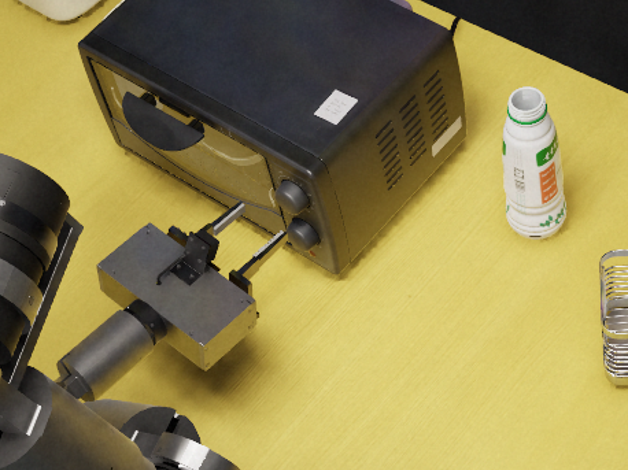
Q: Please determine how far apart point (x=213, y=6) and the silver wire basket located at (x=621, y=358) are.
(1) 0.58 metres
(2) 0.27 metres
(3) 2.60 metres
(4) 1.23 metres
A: (1) 0.58 metres
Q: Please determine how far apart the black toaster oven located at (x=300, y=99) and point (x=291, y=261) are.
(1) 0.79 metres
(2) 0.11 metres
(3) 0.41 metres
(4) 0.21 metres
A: (4) 0.21 metres
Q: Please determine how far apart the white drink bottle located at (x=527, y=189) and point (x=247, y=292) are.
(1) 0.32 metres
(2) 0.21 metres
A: (1) 0.32 metres
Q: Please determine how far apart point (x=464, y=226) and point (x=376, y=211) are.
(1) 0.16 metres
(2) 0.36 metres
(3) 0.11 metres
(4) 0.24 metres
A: (3) 0.11 metres
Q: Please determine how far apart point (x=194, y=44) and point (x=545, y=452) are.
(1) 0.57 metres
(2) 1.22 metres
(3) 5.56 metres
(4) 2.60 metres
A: (1) 0.57 metres
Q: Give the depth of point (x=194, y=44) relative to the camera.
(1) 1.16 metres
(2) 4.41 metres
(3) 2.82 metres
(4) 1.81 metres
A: (4) 1.81 metres
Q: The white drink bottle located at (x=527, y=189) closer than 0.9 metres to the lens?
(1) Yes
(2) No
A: (2) No
